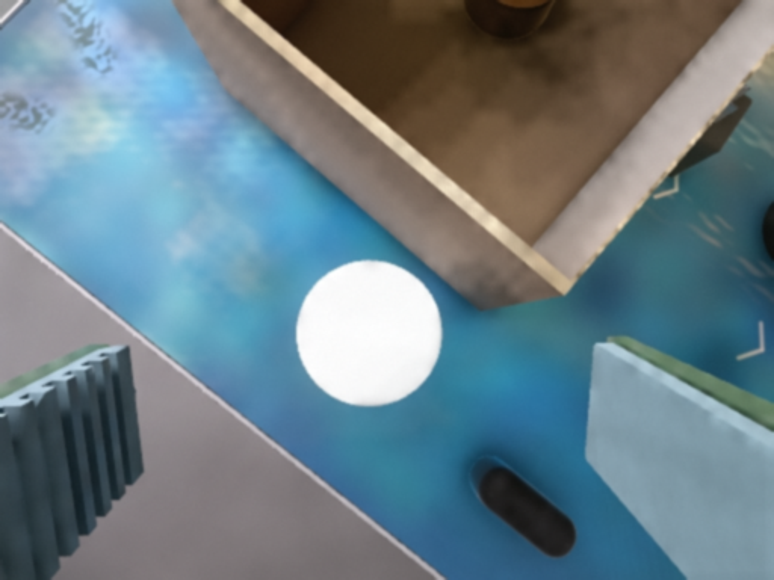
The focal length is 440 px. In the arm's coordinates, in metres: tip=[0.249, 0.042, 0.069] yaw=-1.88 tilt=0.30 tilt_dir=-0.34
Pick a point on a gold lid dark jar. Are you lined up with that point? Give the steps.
Gold lid dark jar: at (514, 20)
Going straight down, the gripper lands at: (366, 375)
Gap right in the picture ≈ 0.088 m
Gap up in the picture ≈ 0.196 m
Picture right, in the arm's axes = (cos(yaw), sin(yaw)) = (cos(-1.88), sin(-1.88)) = (-0.304, -0.953)
Picture up, in the arm's axes = (-sin(yaw), cos(yaw)) = (0.953, -0.304)
Move = gap right * picture right + gap up * picture up = 0.088 * (-0.304, -0.953) + 0.196 * (0.953, -0.304) = (0.160, -0.143) m
New position = tip + move = (0.249, 0.042) + (0.160, -0.143) = (0.409, -0.101) m
Length of the move = sqrt(0.160^2 + (-0.143)^2) = 0.215 m
Lined up (within 0.02 m)? 0.215 >= 0.02, so no
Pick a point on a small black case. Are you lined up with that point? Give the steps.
Small black case: at (499, 479)
Going straight down, the gripper lands at: (366, 375)
Gap right in the picture ≈ 0.063 m
Gap up in the picture ≈ -0.056 m
Picture right, in the arm's axes = (cos(yaw), sin(yaw)) = (cos(-1.88), sin(-1.88)) = (-0.304, -0.953)
Picture up, in the arm's axes = (-sin(yaw), cos(yaw)) = (0.953, -0.304)
Move = gap right * picture right + gap up * picture up = 0.063 * (-0.304, -0.953) + (-0.056) * (0.953, -0.304) = (-0.073, -0.043) m
New position = tip + move = (0.249, 0.042) + (-0.073, -0.043) = (0.176, -0.001) m
Length of the move = sqrt((-0.073)^2 + (-0.043)^2) = 0.085 m
Lined up (within 0.02 m)? 0.085 >= 0.02, so no
